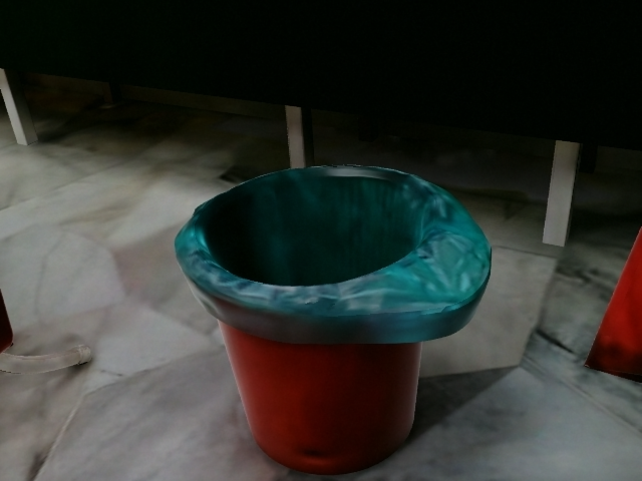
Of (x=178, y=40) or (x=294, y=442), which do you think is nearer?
(x=294, y=442)

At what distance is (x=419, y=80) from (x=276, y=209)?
13.30 inches

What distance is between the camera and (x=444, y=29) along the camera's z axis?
0.922m

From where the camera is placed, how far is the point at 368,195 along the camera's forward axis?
0.772 meters

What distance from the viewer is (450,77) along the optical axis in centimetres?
95.2

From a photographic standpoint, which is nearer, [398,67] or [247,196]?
[247,196]

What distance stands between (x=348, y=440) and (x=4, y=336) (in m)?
0.353

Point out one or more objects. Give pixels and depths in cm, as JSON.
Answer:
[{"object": "red trash bin", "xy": [401, 263], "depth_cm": 58.0}]

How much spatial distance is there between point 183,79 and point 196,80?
0.029 meters

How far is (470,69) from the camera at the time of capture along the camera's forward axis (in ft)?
3.060

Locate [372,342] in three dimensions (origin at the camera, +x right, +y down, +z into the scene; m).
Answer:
(0.045, 0.088, 0.578)

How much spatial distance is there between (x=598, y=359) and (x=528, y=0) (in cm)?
67.4

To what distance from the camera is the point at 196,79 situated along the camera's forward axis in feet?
3.834

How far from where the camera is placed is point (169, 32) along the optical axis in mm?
1146

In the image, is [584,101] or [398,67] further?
[398,67]

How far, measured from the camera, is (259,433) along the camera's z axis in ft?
2.475

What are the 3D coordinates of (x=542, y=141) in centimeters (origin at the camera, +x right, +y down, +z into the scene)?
(46.0, -20.6, 139.4)

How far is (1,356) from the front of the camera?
79.4cm
